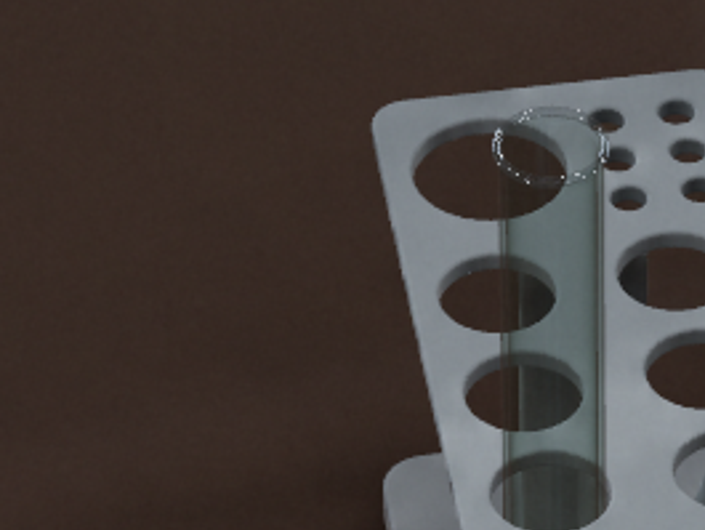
<question>Where along the depth axis is the clear glass test tube at x=570, y=422, counting from the camera? Round it. Reply in plain English.</question>
<answer>Depth: 1.4 metres.</answer>
<question>i need the depth for the spot at x=376, y=443
Round it. Reply in plain English.</question>
<answer>It's roughly 1.6 metres from the lens.</answer>
<question>At what distance from the camera does the spot at x=482, y=201 appear? Round it. Reply in plain English.</question>
<answer>Roughly 1.7 metres.</answer>
<question>How far is the spot at x=280, y=89 from where the picture was taken? Round it. Reply in plain English.</question>
<answer>1.7 metres, roughly.</answer>
<question>Length of the straight line joining the clear glass test tube at x=570, y=422 and the spot at x=9, y=17? Round it. Reply in plain English.</question>
<answer>0.3 metres or so.</answer>
<question>The spot at x=259, y=238 is how far from the camera? Round it. Reply in plain English.</question>
<answer>It's about 1.7 metres away.</answer>
